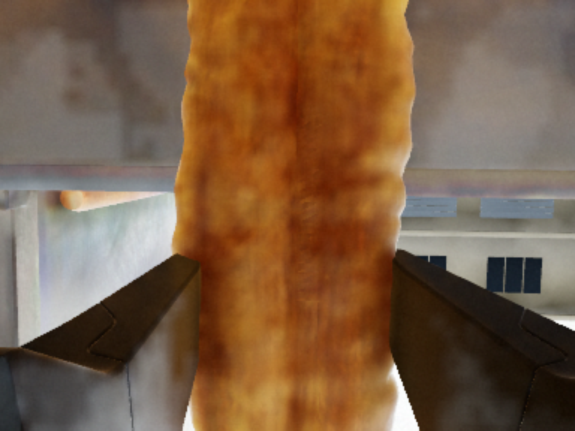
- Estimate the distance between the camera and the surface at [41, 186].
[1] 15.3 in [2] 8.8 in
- 2
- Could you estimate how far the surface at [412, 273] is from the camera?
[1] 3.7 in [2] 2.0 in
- 1
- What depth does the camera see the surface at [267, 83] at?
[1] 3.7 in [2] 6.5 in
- 1
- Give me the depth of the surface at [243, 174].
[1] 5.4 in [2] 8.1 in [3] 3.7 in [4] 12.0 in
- 3
